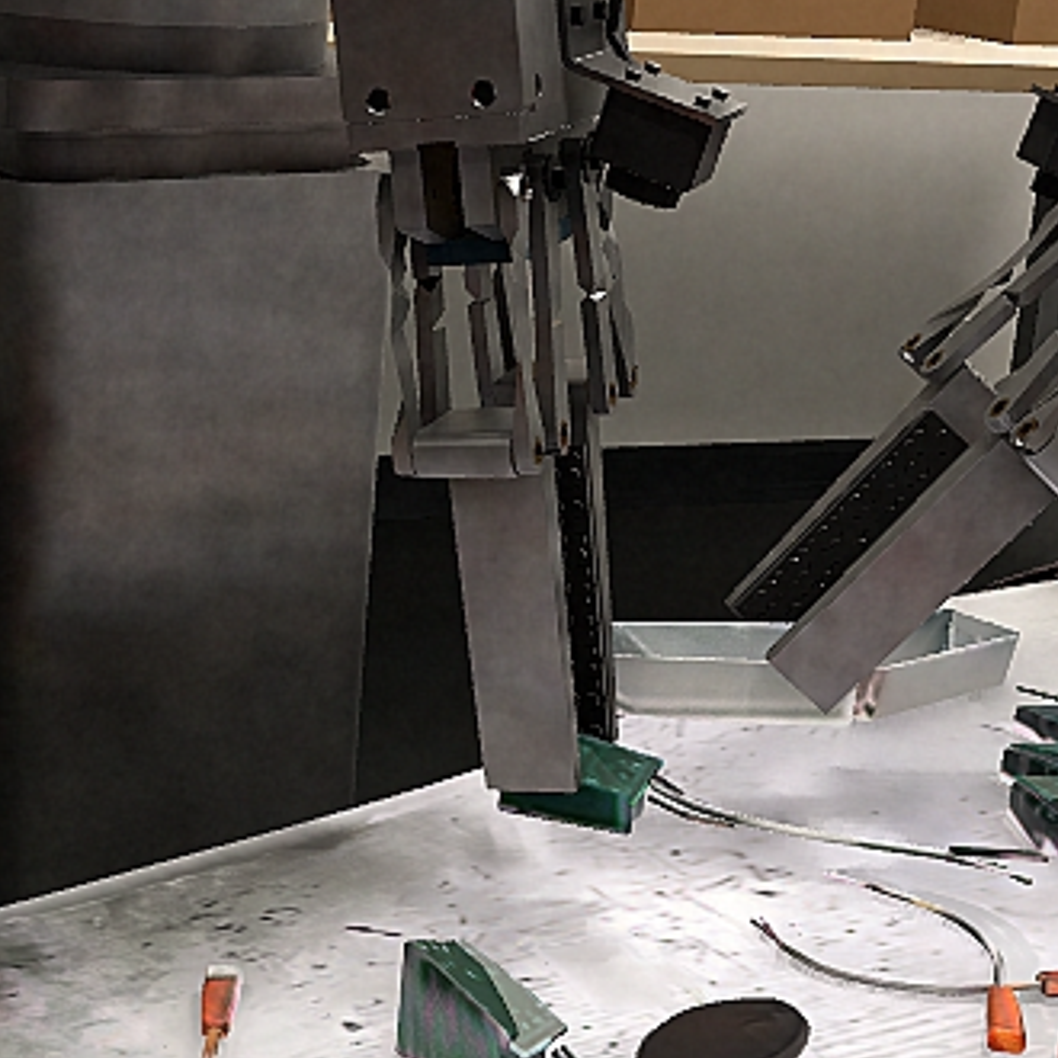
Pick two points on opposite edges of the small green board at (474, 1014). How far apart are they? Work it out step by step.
True size ≈ 3.4 cm
Endpoints: (400, 985), (548, 1044)
Size in pixels = √((548 - 400)² + (1044 - 985)²) = 159 px
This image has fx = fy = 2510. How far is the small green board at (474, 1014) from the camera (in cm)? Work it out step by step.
Distance = focal length × true size / size in pixels = 2510 × 3.4 / 159 = 53.7 cm
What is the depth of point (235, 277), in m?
0.762
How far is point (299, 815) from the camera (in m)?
0.839
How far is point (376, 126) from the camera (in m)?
0.518
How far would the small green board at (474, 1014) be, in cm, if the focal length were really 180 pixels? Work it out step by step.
Distance = focal length × true size / size in pixels = 180 × 3.4 / 159 = 3.8 cm
